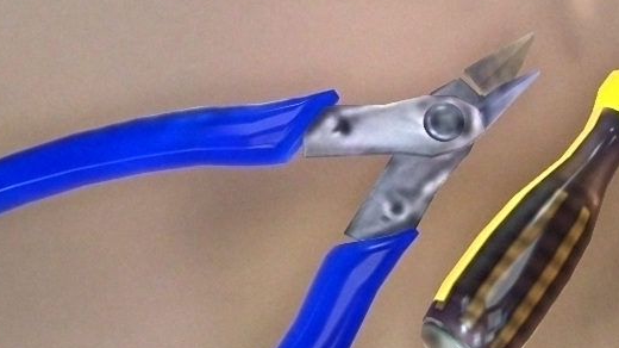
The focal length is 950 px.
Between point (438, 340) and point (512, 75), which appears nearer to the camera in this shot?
point (438, 340)

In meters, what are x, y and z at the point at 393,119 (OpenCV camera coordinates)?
(0.018, -0.011, 0.200)

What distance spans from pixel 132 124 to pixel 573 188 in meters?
0.090

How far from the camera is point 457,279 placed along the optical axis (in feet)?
0.597

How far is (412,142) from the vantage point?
7.81 inches

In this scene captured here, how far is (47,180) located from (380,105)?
0.227 feet

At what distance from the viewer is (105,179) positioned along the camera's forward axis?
201 mm

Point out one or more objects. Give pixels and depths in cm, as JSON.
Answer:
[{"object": "blue handled pliers", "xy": [332, 325], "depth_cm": 18.6}]

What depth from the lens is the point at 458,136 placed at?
0.198 metres

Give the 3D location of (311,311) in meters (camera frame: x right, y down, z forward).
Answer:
(0.001, 0.027, 0.188)

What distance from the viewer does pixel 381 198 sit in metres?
0.198

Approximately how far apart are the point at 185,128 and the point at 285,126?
0.020 meters

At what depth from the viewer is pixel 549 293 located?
0.591 ft

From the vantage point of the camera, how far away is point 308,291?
0.193 m

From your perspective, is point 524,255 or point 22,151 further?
point 22,151

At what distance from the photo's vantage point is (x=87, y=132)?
0.655ft

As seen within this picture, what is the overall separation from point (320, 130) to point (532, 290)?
2.17 inches
